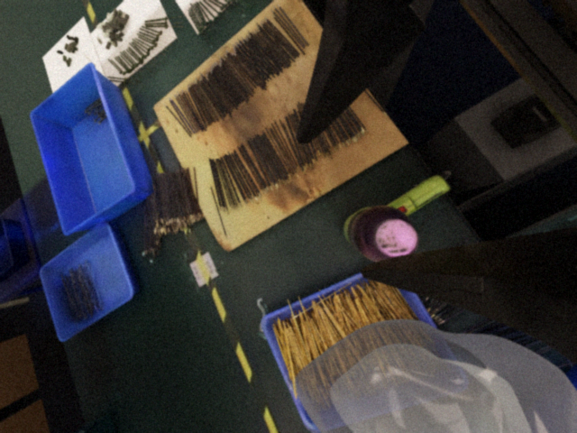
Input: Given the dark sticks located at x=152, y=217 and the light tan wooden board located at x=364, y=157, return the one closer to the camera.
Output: light tan wooden board
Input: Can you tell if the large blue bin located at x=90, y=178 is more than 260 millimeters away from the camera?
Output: Yes
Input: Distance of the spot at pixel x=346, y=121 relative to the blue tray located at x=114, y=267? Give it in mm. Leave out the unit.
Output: 708
